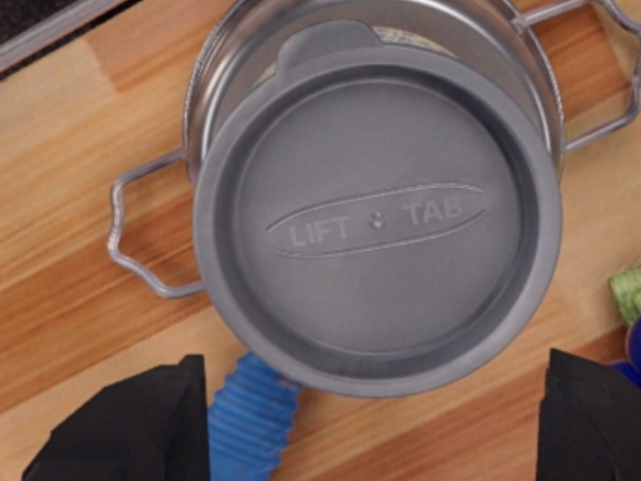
distant one of the point at column 620, row 431, the point at column 116, row 153: The point at column 116, row 153.
estimated 3D distance, the point at column 608, row 64 to the point at column 614, row 258: 5.2 centimetres.
the point at column 542, row 118 depth from viewpoint: 23.2 centimetres.
the point at column 608, row 64 camera distance: 25.7 centimetres.
real distance the point at column 620, row 431 to the point at column 591, row 20: 15.2 centimetres.
the point at column 116, row 153 to the point at column 542, row 118 dist: 10.9 centimetres.
farther from camera (the point at column 591, row 20 vs the point at column 299, row 231): The point at column 591, row 20.
the point at column 614, row 258 depth: 27.2 centimetres.
